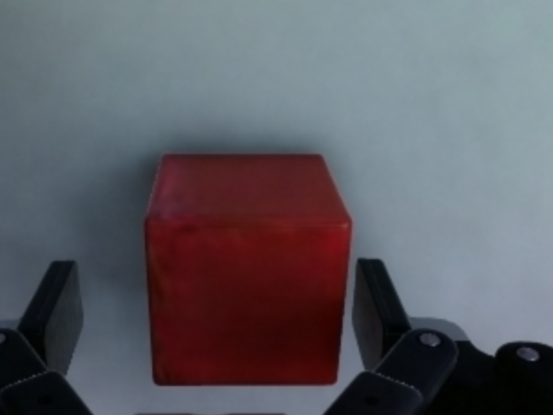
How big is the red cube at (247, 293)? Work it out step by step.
True size ≈ 6.6 cm
Opposite edges: (247, 154), (247, 385)
Size in the image = 385 - 154 = 231 px
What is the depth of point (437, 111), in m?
0.19
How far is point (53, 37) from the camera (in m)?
0.18
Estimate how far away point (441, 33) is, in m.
0.18
